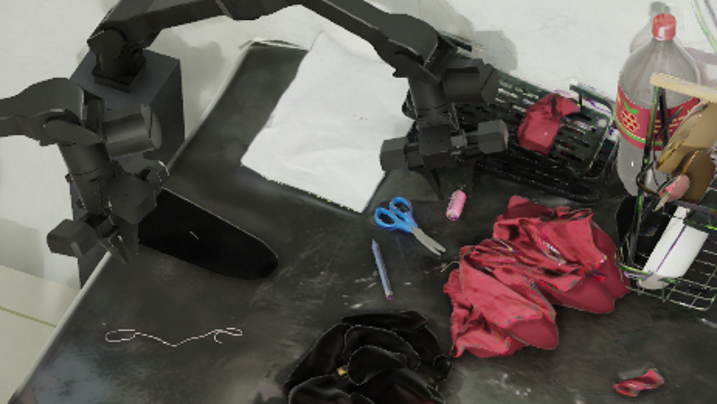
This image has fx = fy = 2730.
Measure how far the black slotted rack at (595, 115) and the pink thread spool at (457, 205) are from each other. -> about 0.26 meters
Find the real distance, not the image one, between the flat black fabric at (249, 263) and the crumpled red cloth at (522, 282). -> about 0.41 meters
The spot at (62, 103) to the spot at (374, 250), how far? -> about 0.69 meters
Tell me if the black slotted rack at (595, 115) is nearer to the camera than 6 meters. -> yes
